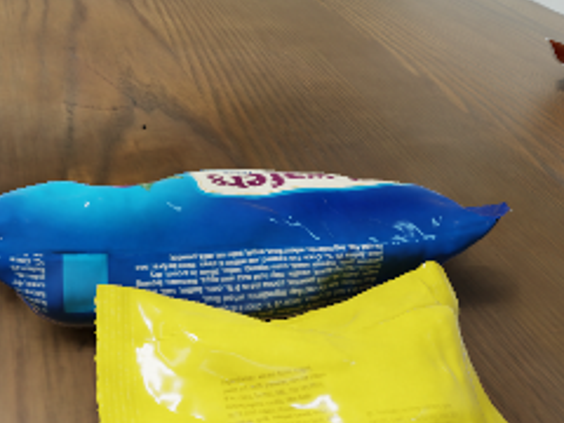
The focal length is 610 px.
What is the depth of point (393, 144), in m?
0.348
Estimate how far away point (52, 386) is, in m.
0.174
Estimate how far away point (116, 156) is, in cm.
28.6
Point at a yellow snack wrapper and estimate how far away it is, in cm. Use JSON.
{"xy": [163, 356], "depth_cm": 16.0}
